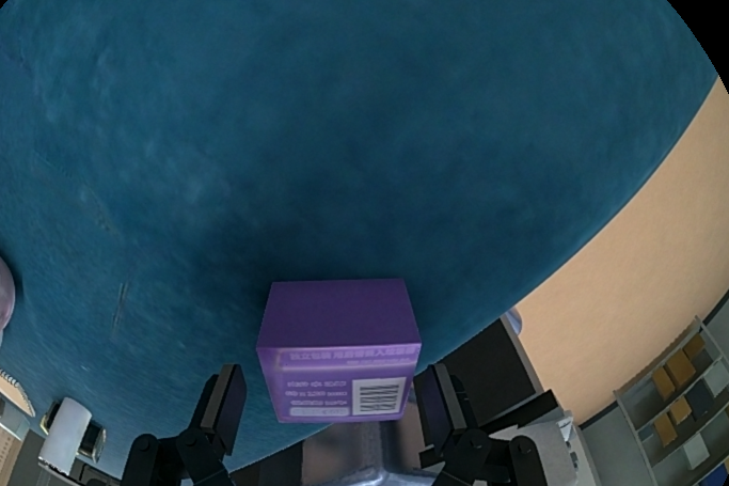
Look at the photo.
Input: tool tip to the spot at pixel (505, 27), distance please
Tell me briefly.
Output: roughly 16.9 cm
Input: what sideways move puts the gripper in line with the spot at pixel (89, 165)? Answer in a sentence.
Output: It's 12.1 cm to the left.
Input: How much should the end effector move right or left, up or down, and forward or back to get to the spot at pixel (163, 118)? Reply in plain English.
Output: To get to the spot at pixel (163, 118): 7.0 cm to the left, 11.5 cm up and 1.9 cm forward.
Input: How far forward of the tool tip is the spot at pixel (89, 165), along the tool axis? Tell me briefly.
Output: The spot at pixel (89, 165): 2.1 cm.
